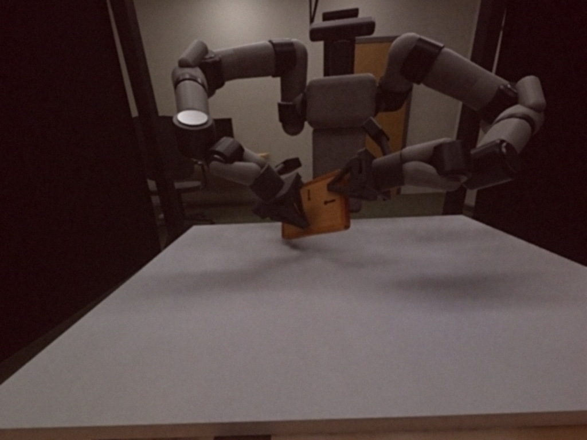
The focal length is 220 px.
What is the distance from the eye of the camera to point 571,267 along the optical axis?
14.71 inches

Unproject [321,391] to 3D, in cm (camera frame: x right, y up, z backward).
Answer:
(2.6, -16.1, -20.4)

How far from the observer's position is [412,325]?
0.271 meters

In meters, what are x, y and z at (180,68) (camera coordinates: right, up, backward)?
(-0.234, 0.315, -0.452)

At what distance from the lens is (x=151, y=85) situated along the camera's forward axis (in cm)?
129.5

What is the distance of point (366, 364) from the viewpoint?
0.226 meters

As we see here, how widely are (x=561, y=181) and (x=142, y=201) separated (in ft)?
7.581

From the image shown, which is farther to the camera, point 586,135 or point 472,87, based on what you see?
point 586,135

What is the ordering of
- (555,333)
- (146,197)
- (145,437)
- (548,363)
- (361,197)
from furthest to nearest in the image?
1. (146,197)
2. (361,197)
3. (555,333)
4. (548,363)
5. (145,437)

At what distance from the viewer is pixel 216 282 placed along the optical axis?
376 millimetres

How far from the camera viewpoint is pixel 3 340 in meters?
0.841

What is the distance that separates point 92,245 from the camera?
3.724 feet

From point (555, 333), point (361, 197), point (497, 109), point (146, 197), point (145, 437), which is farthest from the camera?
point (146, 197)

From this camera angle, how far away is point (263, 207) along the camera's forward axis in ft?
1.307

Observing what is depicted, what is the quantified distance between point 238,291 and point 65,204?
1.183 metres

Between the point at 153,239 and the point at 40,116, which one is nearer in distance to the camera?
the point at 40,116

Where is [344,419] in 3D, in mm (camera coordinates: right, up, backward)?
(43, -168, -183)

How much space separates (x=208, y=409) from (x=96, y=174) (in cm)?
139.7

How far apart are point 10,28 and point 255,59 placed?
3.374ft

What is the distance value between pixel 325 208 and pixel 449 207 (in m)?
1.449

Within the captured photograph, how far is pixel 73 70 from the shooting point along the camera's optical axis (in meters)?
1.015

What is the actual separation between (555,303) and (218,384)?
0.442 meters

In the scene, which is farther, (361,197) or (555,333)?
(361,197)
